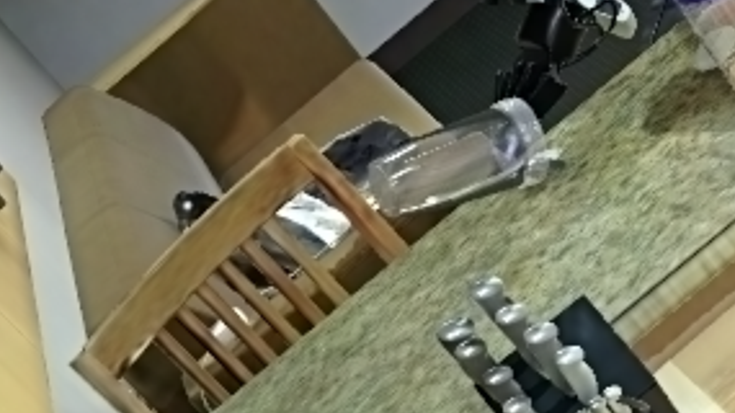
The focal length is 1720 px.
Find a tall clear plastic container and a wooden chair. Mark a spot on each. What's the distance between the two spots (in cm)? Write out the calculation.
Tall clear plastic container: pixel (511, 127), depth ≈ 194.2 cm
Wooden chair: pixel (189, 249), depth ≈ 243.4 cm
Difference across the image ≈ 46.5 cm
Depth difference = 243.4 - 194.2 = 49.2 cm
Distance = √(difference across the image² + depth difference²) = √(46.5² + 49.2²) = 67.7 cm
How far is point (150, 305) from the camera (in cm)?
241.2
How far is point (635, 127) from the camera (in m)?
1.969
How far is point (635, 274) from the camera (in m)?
1.727
